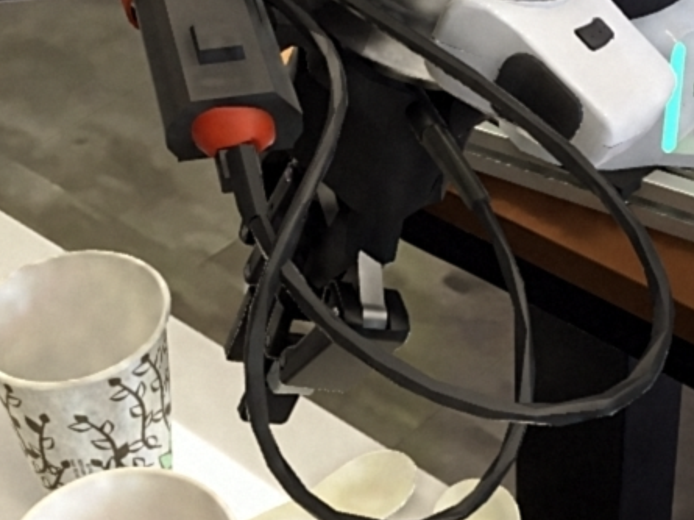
- In this picture, how far from the camera is the paper cup at pixel 35,344 in cm? No need to be exact.
- It's about 71 centimeters away.
- What's the camera's distance to the spot at 521,480 in cm? No need to be exact.
- About 136 centimeters from the camera.
- Say the depth of the spot at 97,366. Answer in cm. No need to be exact.
- Estimated at 73 centimeters.
